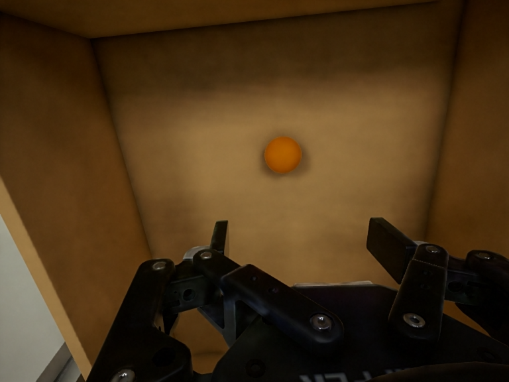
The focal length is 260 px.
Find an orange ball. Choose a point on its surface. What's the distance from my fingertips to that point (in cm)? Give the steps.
Where the fingertips would meet: pixel (295, 224), depth ~ 17.2 cm
Orange ball: pixel (290, 152), depth ~ 26.4 cm
Forward = object depth - fingertip depth = 26.4 - 17.2 = 9.2 cm
Right of the fingertips ~ 1.0 cm
Down from the fingertips ~ -6.2 cm
Total distance = sqrt(forward**2 + right**2 + down**2) = sqrt(9.2**2 + 1.0**2 + (-6.2)**2) = 11.1 cm
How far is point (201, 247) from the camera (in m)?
0.128
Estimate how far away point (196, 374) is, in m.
0.070
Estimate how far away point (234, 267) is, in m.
0.101
